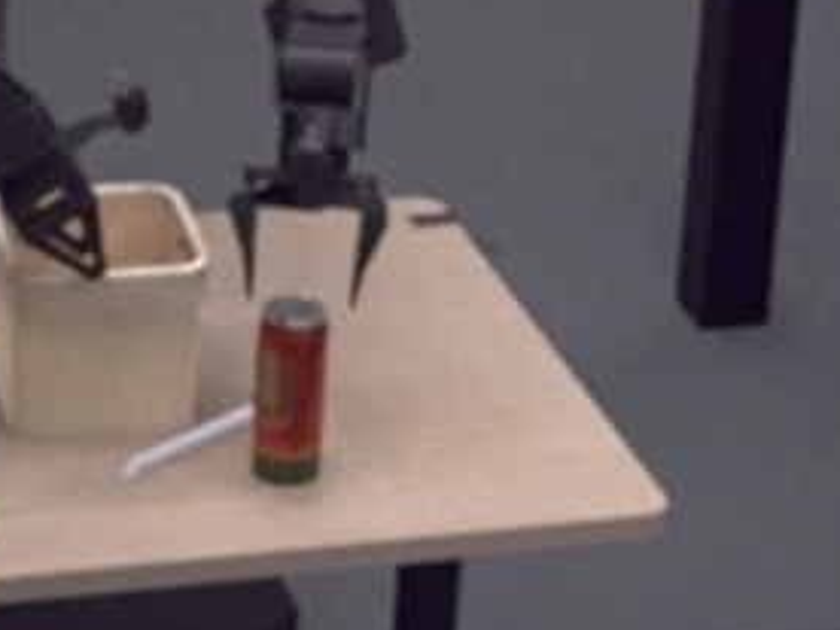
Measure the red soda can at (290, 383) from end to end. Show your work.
Real size ≈ 15.4 cm
Opposite edges: (284, 492), (295, 295)
Size in the image = √((295 - 284)² + (492 - 295)²) = 197 px
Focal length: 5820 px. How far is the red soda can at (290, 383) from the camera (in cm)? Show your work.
Distance from the camera = focal length · real size / size in the image = 5820 · 15.4 / 197 = 455.0 cm
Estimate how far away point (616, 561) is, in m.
5.794
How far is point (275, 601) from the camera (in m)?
5.169
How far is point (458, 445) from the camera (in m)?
4.622
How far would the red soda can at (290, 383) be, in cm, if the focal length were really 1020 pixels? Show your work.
Distance from the camera = focal length · real size / size in the image = 1020 · 15.4 / 197 = 79.7 cm
